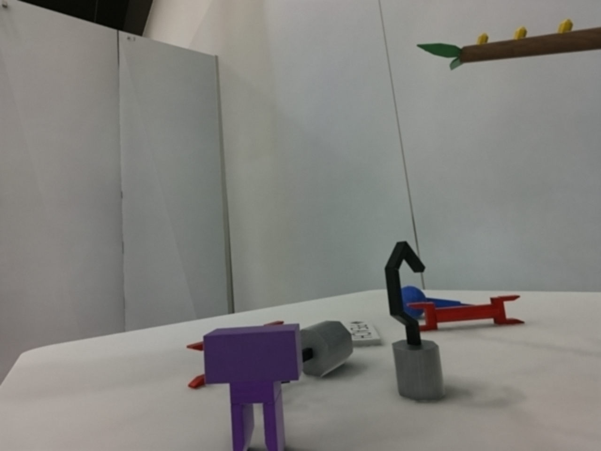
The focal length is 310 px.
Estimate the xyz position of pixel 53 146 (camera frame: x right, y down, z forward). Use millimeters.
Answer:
(-883, -281, 1125)

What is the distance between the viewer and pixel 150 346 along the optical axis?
31.4cm

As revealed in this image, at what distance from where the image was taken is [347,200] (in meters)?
0.781

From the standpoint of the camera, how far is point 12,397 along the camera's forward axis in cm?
19.8

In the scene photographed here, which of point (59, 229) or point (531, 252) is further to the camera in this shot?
point (59, 229)

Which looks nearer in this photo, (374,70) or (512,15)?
(512,15)

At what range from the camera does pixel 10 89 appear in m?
1.075

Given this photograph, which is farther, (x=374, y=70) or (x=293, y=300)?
(x=293, y=300)

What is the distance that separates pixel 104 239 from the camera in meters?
1.181

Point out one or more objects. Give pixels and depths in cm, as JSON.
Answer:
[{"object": "clip", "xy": [249, 362], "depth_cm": 11.1}, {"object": "tree", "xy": [552, 46], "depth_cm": 15.9}, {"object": "big weight", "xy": [324, 337], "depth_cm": 18.8}, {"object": "red forked bar", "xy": [471, 312], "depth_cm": 27.5}]

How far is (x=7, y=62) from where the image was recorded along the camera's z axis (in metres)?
1.080

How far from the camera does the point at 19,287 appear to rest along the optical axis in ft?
3.356

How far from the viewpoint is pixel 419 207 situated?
24.49 inches

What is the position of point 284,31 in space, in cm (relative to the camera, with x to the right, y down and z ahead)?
(-5.2, -62.6, 101.6)

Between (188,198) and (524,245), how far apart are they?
45.76 inches

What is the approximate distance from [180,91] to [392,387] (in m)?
1.489

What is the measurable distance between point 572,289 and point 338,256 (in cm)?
46.3

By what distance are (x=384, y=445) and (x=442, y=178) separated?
55.0 cm
